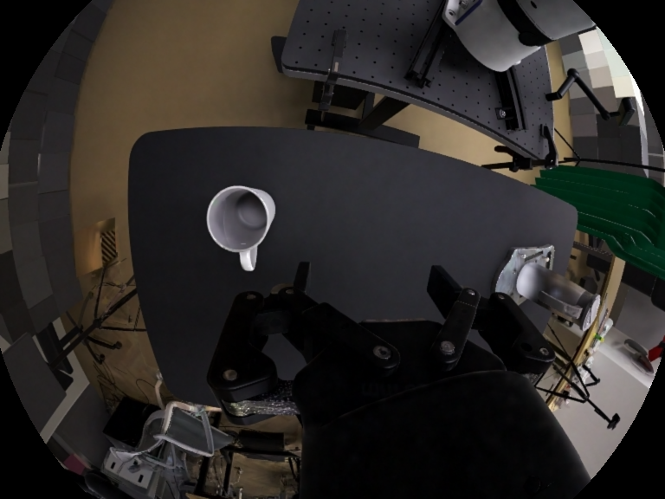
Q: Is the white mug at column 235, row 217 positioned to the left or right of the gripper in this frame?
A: Left
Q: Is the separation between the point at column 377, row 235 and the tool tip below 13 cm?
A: No
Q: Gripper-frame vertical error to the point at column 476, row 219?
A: Down by 3.2 cm
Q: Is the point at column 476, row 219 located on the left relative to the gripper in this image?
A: No
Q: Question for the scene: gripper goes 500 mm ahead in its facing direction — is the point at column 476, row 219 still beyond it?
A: No
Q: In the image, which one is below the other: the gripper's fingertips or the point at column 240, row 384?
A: The point at column 240, row 384
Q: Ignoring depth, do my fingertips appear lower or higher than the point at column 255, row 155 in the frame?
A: Lower
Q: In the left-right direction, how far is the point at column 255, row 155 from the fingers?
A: Left by 15.5 cm
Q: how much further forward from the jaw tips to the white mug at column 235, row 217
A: Approx. 22.2 cm
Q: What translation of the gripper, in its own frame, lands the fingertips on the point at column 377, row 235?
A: Right by 6.2 cm, then down by 6.1 cm, then forward by 26.2 cm
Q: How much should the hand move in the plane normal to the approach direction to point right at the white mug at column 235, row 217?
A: Left by 18.7 cm, then down by 1.4 cm
